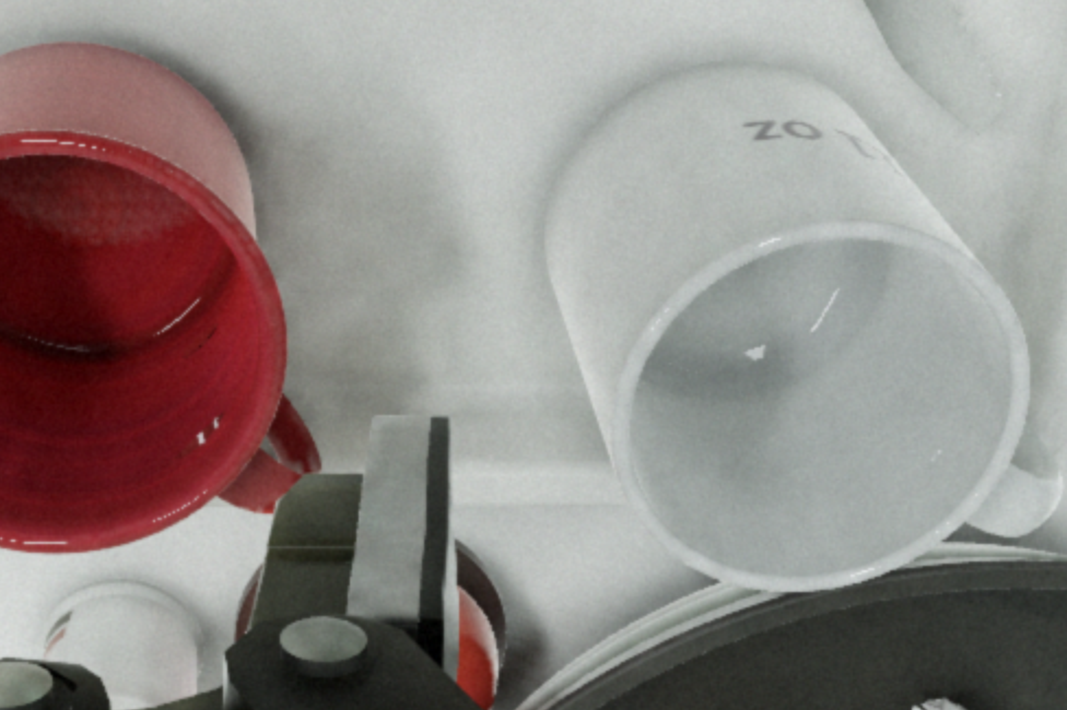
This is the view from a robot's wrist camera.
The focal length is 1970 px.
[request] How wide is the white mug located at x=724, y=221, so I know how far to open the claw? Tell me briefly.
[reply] About 7.7 centimetres, judging by the image.
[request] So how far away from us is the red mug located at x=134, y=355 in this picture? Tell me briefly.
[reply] I'd estimate 47.0 centimetres.
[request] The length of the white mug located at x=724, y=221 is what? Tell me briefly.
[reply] 12.0 centimetres end to end.
